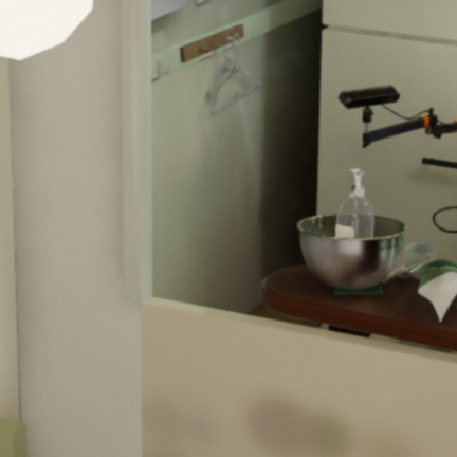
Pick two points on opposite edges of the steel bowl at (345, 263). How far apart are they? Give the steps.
Real size ≈ 22.6 cm
Edge pixels: (301, 249), (400, 254)
Size in pixels = sqrt((400 - 301)^2 + (254 - 249)^2) = 99 px
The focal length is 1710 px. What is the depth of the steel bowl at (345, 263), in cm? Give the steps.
Distance from the camera = focal length * real size / size in pixels = 1710 * 22.6 / 99 = 390.4 cm
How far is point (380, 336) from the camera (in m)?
4.08
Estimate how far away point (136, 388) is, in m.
4.01
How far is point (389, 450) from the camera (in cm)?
381.2
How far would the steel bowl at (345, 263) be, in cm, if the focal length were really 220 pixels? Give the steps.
Distance from the camera = focal length * real size / size in pixels = 220 * 22.6 / 99 = 50.2 cm
